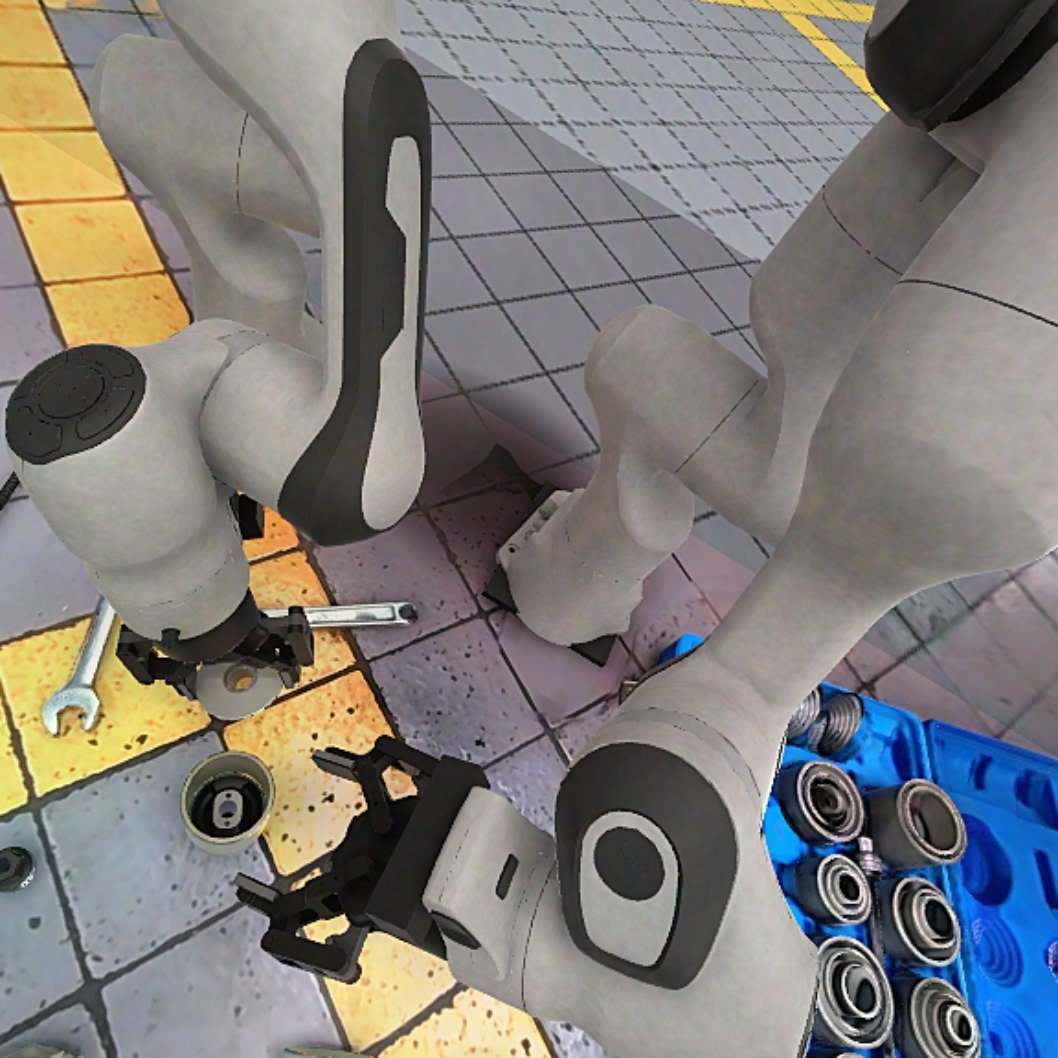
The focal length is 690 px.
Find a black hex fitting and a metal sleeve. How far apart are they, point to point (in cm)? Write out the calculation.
Black hex fitting: at (15, 856), depth ≈ 53.8 cm
Metal sleeve: at (204, 844), depth ≈ 52.4 cm
Gap in the image plane ≈ 15.4 cm
Depth gap = 53.8 - 52.4 = 1.4 cm
Total distance = √(gap in the image plane² + depth gap²) = √(15.4² + 1.4²) = 15.5 cm
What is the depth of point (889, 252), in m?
0.404
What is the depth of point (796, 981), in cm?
31.1
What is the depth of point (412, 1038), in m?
0.590
